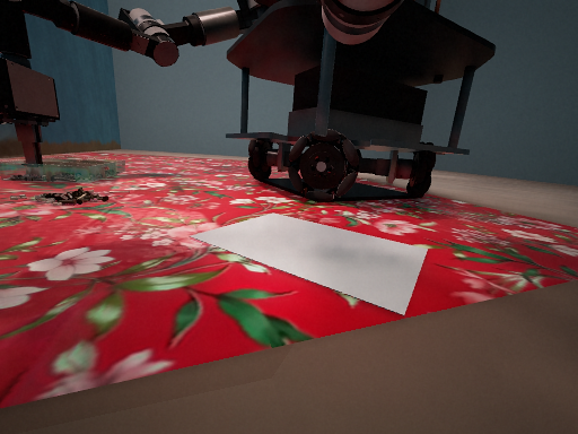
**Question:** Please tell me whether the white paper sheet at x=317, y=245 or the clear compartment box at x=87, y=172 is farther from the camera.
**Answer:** Farther: the clear compartment box

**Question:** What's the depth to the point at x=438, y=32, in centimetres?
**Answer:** It's about 42.2 cm away.

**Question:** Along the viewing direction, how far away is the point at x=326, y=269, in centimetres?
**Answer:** The point at x=326, y=269 sits about 21.4 cm away.

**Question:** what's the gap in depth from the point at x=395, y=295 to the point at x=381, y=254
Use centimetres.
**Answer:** It's 7.3 cm farther away.

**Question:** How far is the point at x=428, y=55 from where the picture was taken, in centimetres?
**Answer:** Estimated at 52.2 cm.

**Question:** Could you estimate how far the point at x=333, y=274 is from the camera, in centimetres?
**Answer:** The camera is 20.7 cm from the point at x=333, y=274.

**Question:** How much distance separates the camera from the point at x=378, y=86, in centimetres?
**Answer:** That's 61.1 cm.

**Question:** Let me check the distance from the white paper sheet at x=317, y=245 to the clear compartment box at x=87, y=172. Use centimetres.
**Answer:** I'd say 51.0 cm.

